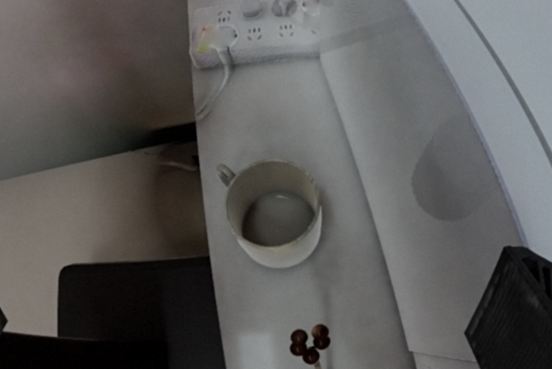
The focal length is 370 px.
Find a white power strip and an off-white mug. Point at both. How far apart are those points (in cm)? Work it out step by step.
White power strip: pixel (264, 19), depth ~ 49.3 cm
Off-white mug: pixel (269, 197), depth ~ 40.1 cm
Difference across the image ~ 22.8 cm
Depth difference = 49.3 - 40.1 = 9.2 cm
Straight-line distance = sqrt(difference across the image**2 + depth difference**2) = sqrt(22.8**2 + 9.2**2) = 24.6 cm
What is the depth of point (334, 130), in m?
0.436
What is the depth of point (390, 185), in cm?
28.6
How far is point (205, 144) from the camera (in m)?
0.450
